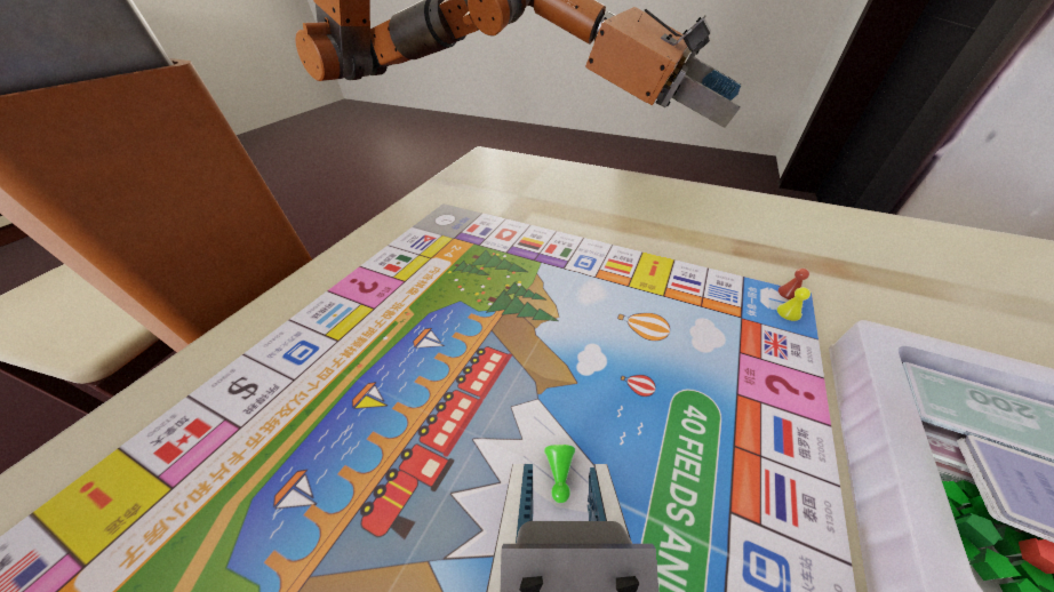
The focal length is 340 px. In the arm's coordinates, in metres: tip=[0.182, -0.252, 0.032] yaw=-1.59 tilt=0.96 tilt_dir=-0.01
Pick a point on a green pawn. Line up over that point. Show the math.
Green pawn: pixel (552, 453)
Spot straight below the gripper: (558, 509)
Error right in the image ≈ -0.002 m
Error up in the image ≈ 0.023 m
Image right, in the arm's axes = (cos(yaw), sin(yaw)) = (cos(-1.59), sin(-1.59)) = (-0.019, -1.000)
Image up, in the arm's axes = (-sin(yaw), cos(yaw)) = (1.000, -0.019)
Move = error right * image right + error up * image up = -0.002 * (-0.019, -1.000) + 0.023 * (1.000, -0.019) = (0.023, 0.002) m
Target = tip + move = (0.182, -0.252) + (0.023, 0.002) = (0.205, -0.250) m
Distance to move = sqrt(0.023^2 + 0.002^2) = 0.023 m
Lined up to begin with (within 0.02 m)? 0.023 >= 0.02, so no
